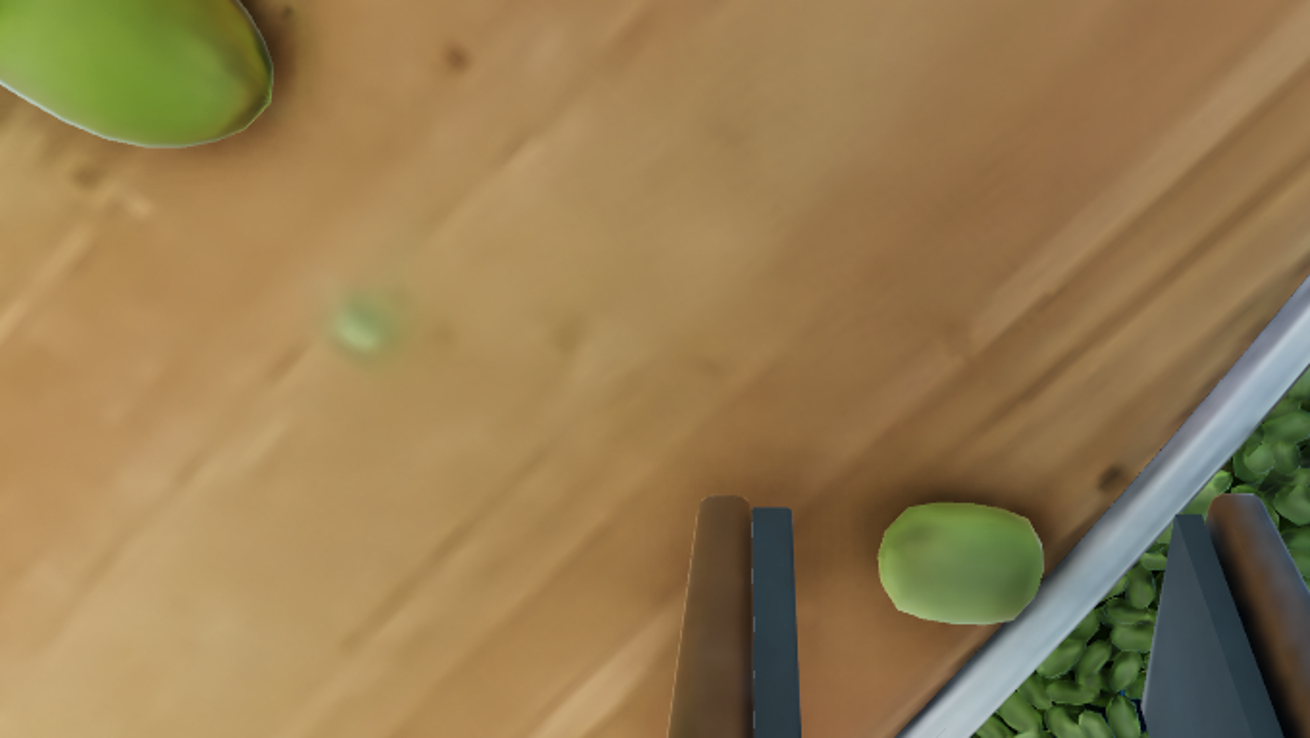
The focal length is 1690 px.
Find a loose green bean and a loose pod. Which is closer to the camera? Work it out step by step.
Loose green bean: at (969, 555), depth ≈ 13.7 cm
Loose pod: at (99, 24), depth ≈ 11.5 cm
Comparison: 11.5 < 13.7
Closer to the camera: loose pod
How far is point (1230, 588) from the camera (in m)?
0.123
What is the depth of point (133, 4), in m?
0.115
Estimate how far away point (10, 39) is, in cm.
11.6
